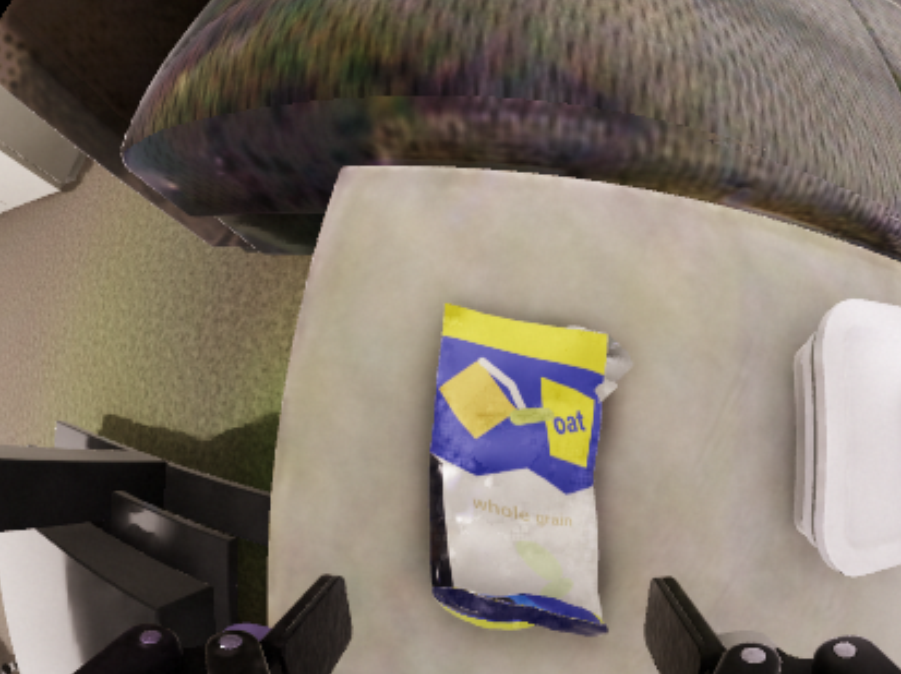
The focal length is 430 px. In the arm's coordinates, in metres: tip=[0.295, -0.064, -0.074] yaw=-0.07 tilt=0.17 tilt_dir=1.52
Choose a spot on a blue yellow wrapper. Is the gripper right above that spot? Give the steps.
Blue yellow wrapper: at (542, 454)
Where the gripper would land: (499, 574)
Gap right in the picture ~ 0.014 m
Gap up in the picture ~ 0.041 m
Picture right, in the arm's axes = (cos(yaw), sin(yaw)) = (cos(-0.07), sin(-0.07)) = (0.998, -0.070)
Picture up, in the arm's axes = (-sin(yaw), cos(yaw)) = (0.070, 0.998)
Move = gap right * picture right + gap up * picture up = 0.014 * (0.998, -0.070) + 0.041 * (0.070, 0.998) = (0.017, 0.040) m
Goal = tip + move = (0.295, -0.064) + (0.017, 0.040) = (0.312, -0.024) m
Distance to move = sqrt(0.017**2 + 0.040**2) = 0.043 m
Lined up (within 0.02 m)? 0.043 >= 0.02, so no
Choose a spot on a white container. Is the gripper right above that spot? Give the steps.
White container: at (871, 419)
Where the gripper would land: (499, 574)
Gap right in the picture ~ 0.138 m
Gap up in the picture ~ 0.048 m
Picture right, in the arm's axes = (cos(yaw), sin(yaw)) = (cos(-0.07), sin(-0.07)) = (0.998, -0.070)
Picture up, in the arm's axes = (-sin(yaw), cos(yaw)) = (0.070, 0.998)
Move = gap right * picture right + gap up * picture up = 0.138 * (0.998, -0.070) + 0.048 * (0.070, 0.998) = (0.141, 0.038) m
Goal = tip + move = (0.295, -0.064) + (0.141, 0.038) = (0.436, -0.026) m
Distance to move = sqrt(0.141**2 + 0.038**2) = 0.146 m
Lined up (within 0.02 m)? 0.146 >= 0.02, so no
